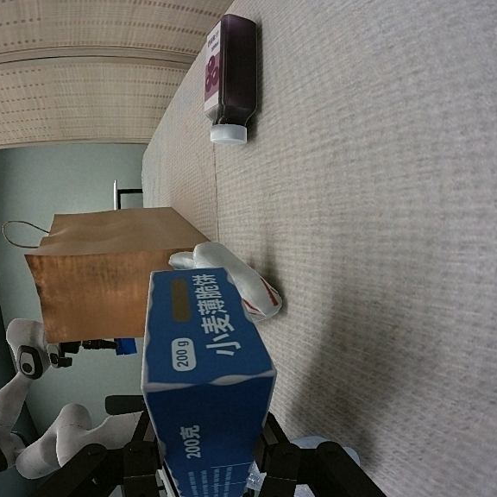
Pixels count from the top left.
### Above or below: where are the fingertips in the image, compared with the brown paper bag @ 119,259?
Below.

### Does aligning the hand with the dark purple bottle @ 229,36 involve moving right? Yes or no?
Yes.

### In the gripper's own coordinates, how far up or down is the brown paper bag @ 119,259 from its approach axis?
6.7 cm up.

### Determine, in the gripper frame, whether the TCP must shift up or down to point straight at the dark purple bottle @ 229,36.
Up.

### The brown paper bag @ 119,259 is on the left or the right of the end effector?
Left.

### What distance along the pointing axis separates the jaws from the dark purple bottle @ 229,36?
Approximately 11.7 cm.

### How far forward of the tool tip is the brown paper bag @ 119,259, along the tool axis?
Approximately 22.0 cm.

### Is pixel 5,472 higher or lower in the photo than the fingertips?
Lower.

